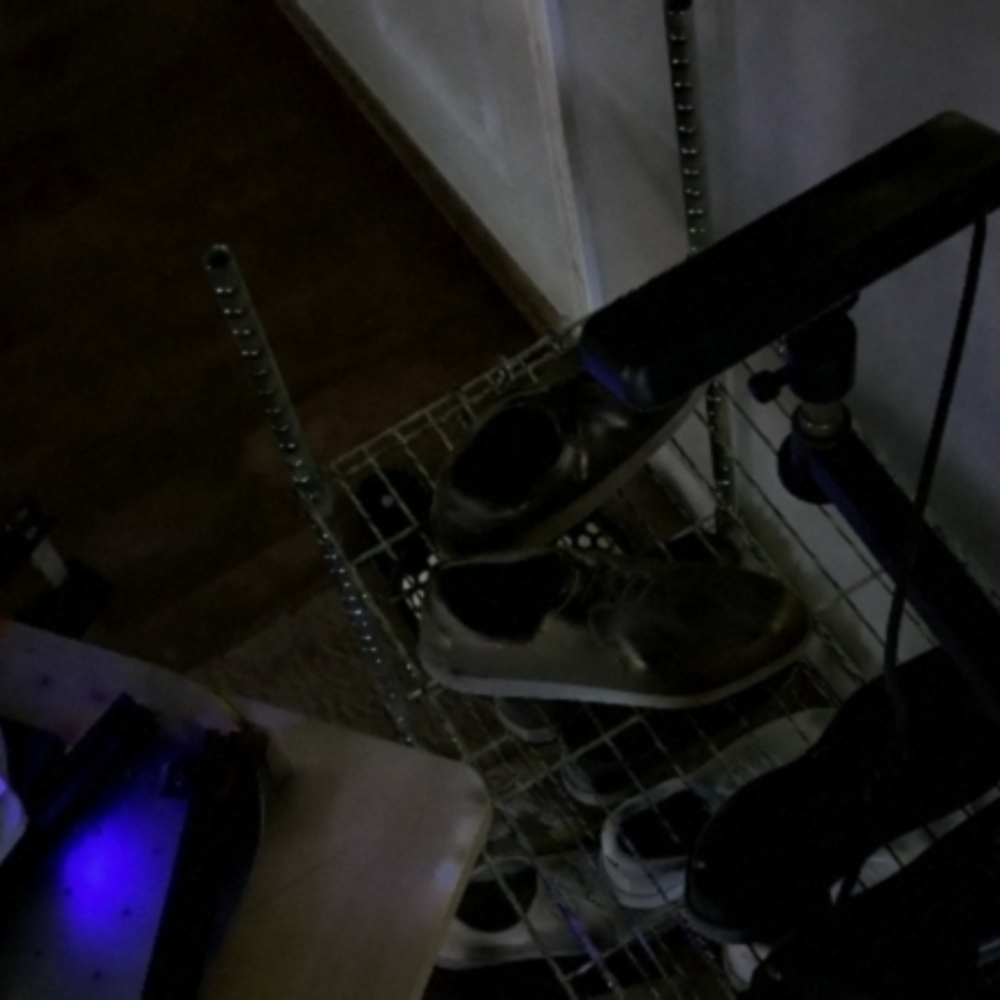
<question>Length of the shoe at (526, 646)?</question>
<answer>Estimated 0.28 meters.</answer>
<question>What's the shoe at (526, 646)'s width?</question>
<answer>Around 0.11 meters, I'd say.</answer>
